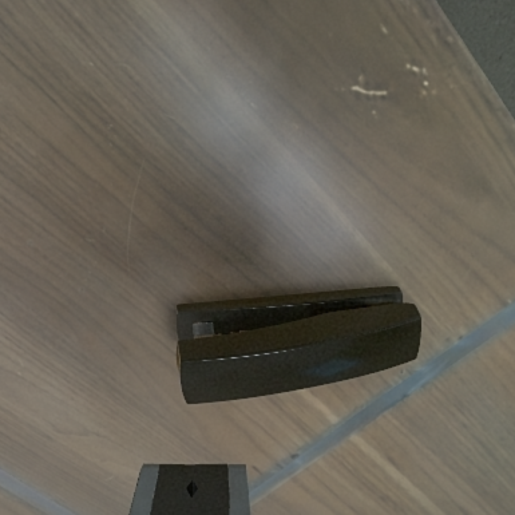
[request] Closer to the jaws, the spot at pixel (24,363) or is it the black stapler at pixel (339,340)?
[reply] black stapler at pixel (339,340)
